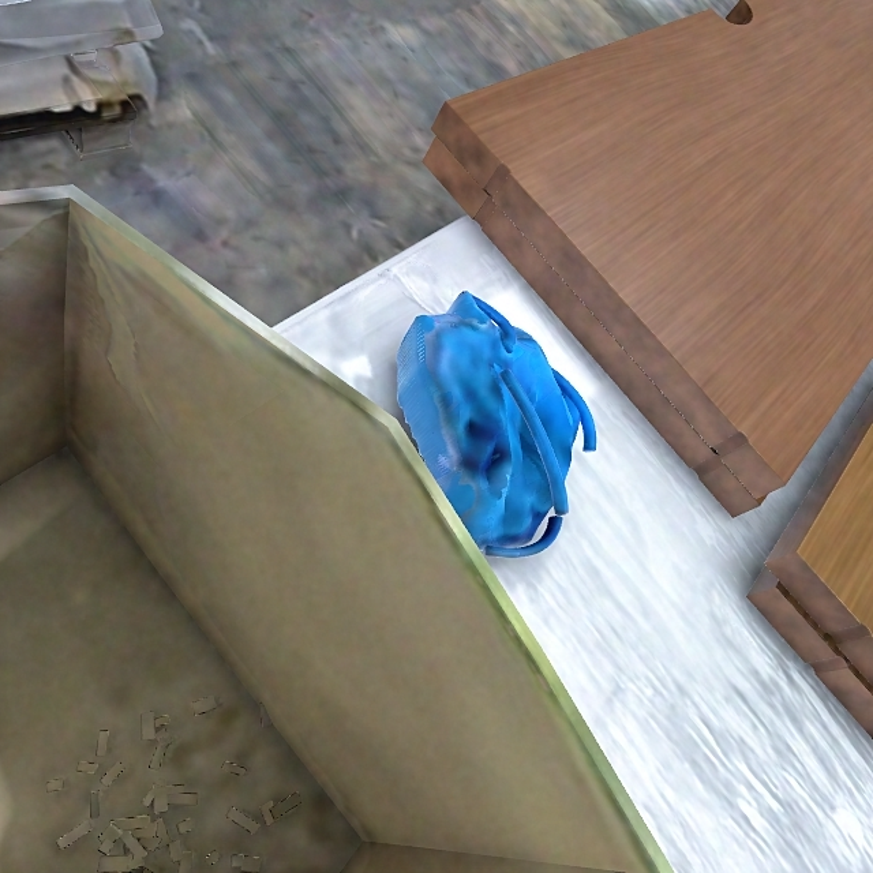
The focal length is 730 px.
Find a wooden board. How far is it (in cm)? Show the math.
Location: (498, 232)
Edge pixels: (425, 154), (752, 509)
Apparent size = sqrt((752 - 425)^2 + (509 - 154)^2) = 483 px
Physical size ≈ 31.7 cm
Distance = focal length * physical size / apparent size = 730 * 31.7 / 483 = 47.9 cm
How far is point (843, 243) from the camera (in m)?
0.597
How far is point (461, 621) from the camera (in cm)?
18.9
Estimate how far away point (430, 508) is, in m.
0.183
